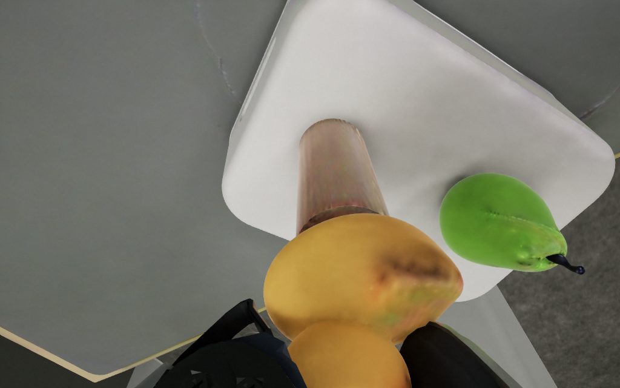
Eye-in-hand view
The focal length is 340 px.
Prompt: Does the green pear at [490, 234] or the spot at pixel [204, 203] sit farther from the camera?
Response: the spot at pixel [204, 203]

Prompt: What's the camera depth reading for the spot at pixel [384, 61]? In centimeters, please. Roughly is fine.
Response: approx. 20 cm

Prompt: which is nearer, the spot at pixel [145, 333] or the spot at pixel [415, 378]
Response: the spot at pixel [415, 378]

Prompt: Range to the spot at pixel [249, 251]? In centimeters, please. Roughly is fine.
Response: approx. 41 cm

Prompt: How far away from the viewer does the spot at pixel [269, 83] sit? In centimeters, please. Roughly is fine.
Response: approx. 21 cm

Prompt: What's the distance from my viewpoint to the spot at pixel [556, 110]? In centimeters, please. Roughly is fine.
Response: approx. 23 cm

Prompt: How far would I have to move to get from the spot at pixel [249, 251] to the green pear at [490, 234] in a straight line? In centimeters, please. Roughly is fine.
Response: approx. 28 cm

